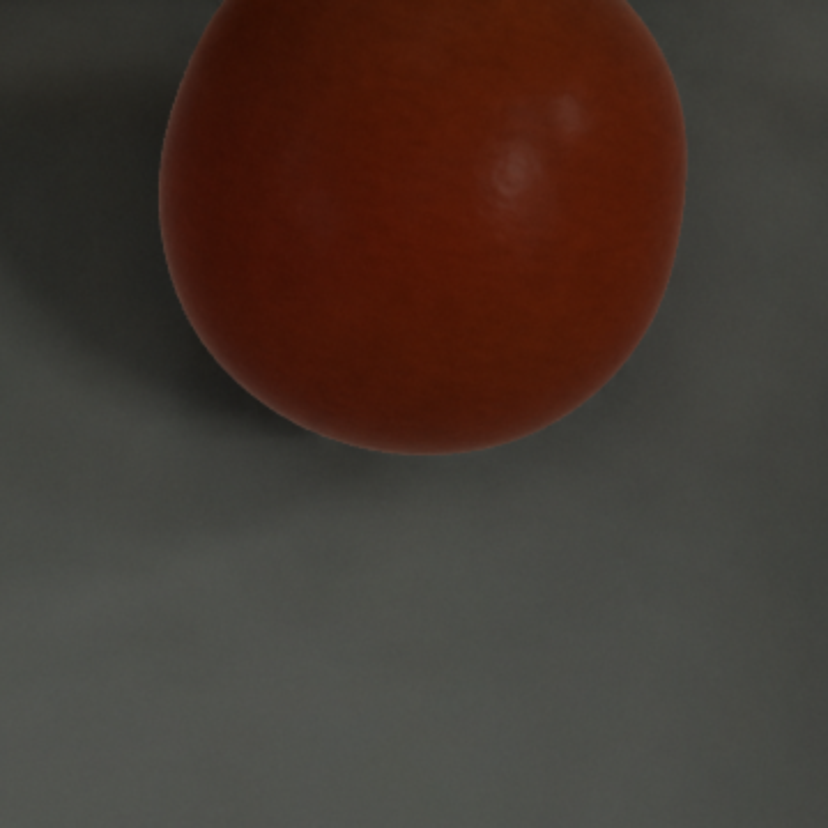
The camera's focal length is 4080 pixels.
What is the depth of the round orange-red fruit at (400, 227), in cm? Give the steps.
Actual size ≈ 7.3 cm
Edge pixels: (161, 227), (680, 227)
Size in the image = 680 − 161 = 519 px
Depth = focal length × actual size / size in the image = 4080 × 7.3 / 519 = 57.4 cm
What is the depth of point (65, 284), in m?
0.622
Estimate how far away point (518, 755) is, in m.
0.601
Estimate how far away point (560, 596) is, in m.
0.608
